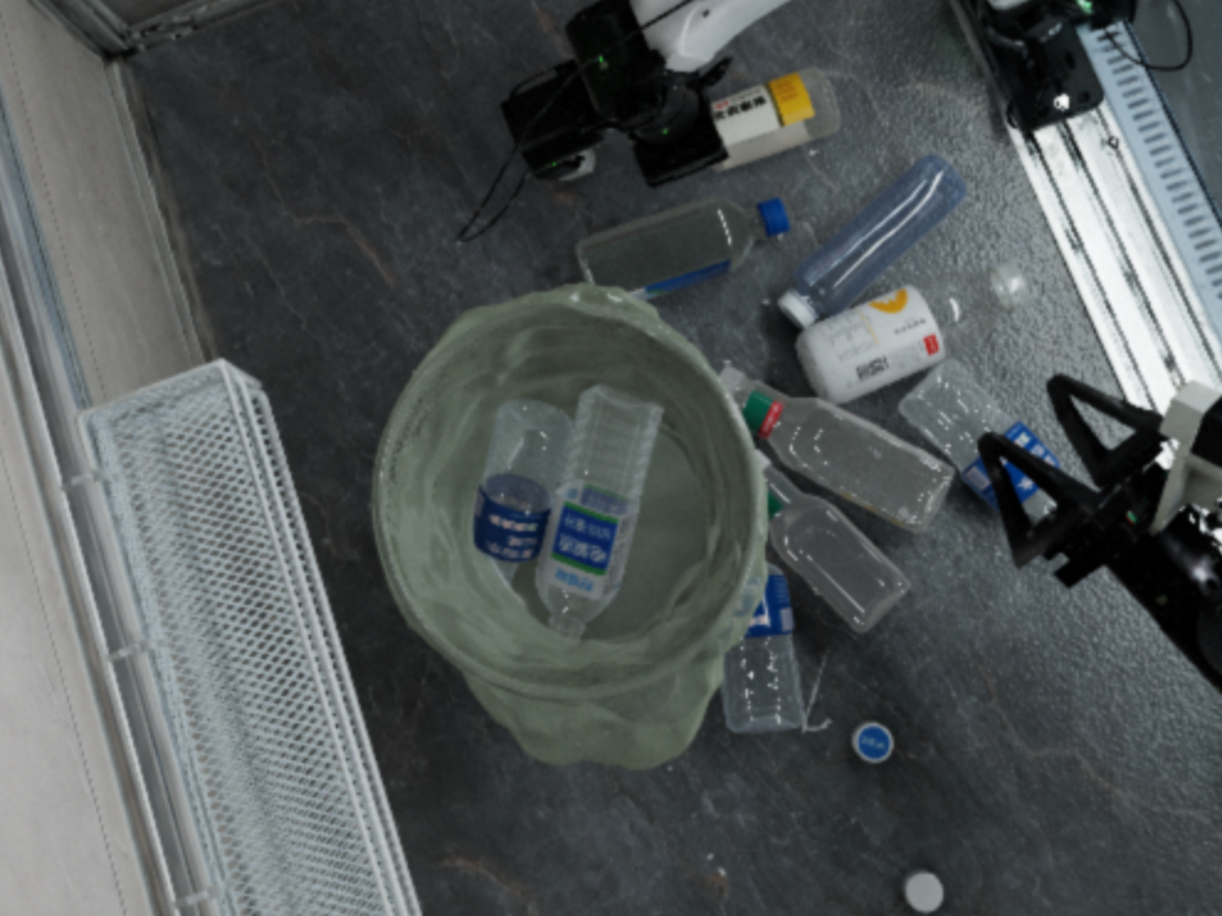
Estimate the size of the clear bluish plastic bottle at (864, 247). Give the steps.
Actual size ≈ 16.4 cm
Endpoints: (807, 300), (952, 167)
Size in pixels = sqrt((952 - 807)^2 + (300 - 167)^2) = 197 px
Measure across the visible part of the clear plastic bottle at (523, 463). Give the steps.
Actual size ≈ 15.4 cm
Endpoints: (493, 579), (540, 400)
Size in pixels = sqrt((540 - 493)^2 + (579 - 400)^2) = 185 px
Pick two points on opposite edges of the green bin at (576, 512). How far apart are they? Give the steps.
Actual size ≈ 29.5 cm
Endpoints: (431, 350), (723, 676)
Size in pixels = sqrt((723 - 431)^2 + (676 - 350)^2) = 438 px
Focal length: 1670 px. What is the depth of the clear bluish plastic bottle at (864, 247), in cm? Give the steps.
Distance from the camera = focal length * actual size / size in pixels = 1670 * 16.4 / 197 = 139.0 cm
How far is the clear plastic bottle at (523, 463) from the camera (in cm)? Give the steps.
Distance from the camera = focal length * actual size / size in pixels = 1670 * 15.4 / 185 = 139.0 cm
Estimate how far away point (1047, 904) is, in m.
1.301
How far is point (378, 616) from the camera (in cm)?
141.7
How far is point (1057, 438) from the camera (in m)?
1.378
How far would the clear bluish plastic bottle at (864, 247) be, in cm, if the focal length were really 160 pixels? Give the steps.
Distance from the camera = focal length * actual size / size in pixels = 160 * 16.4 / 197 = 13.3 cm
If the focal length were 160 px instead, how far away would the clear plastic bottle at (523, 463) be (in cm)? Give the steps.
Distance from the camera = focal length * actual size / size in pixels = 160 * 15.4 / 185 = 13.3 cm
